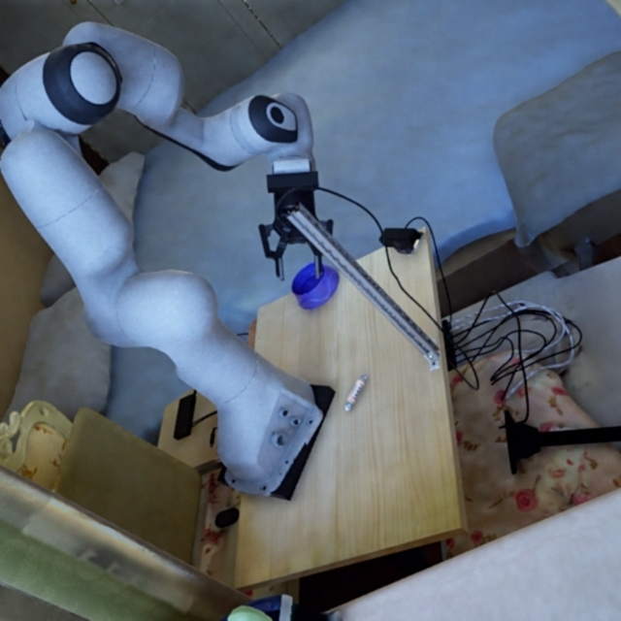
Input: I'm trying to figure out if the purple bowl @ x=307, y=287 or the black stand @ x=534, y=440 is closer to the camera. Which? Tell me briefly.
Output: It looks like the black stand is nearer.
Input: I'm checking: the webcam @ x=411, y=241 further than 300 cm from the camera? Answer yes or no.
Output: No
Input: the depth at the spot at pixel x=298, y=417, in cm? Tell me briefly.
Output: Approximately 125 cm.
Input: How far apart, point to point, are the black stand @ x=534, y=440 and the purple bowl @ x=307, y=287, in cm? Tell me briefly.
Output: Roughly 54 cm in a straight line.
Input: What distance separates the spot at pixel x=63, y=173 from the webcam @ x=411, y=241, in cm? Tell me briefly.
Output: 63 cm or so.
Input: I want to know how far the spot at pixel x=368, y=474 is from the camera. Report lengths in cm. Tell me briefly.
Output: The depth is 115 cm.
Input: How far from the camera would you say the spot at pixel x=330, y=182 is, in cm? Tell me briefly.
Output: Its depth is about 219 cm.
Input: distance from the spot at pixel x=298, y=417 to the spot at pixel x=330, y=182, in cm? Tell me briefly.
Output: Just about 109 cm.
